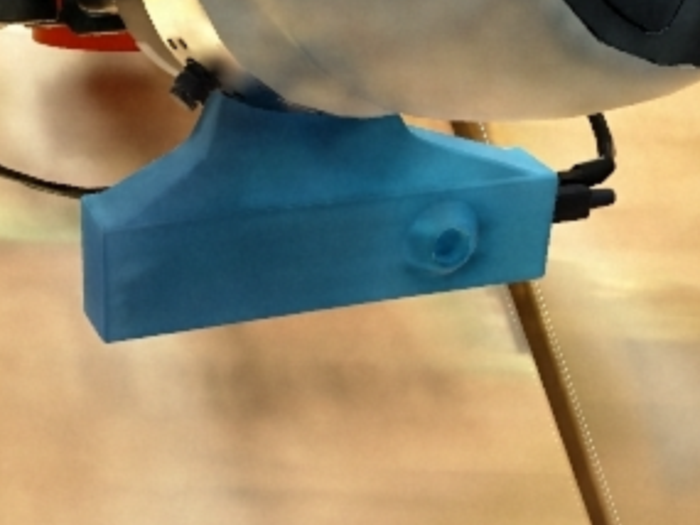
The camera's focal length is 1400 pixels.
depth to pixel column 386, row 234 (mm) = 390
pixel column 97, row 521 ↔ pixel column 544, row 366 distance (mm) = 169
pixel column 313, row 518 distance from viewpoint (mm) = 398
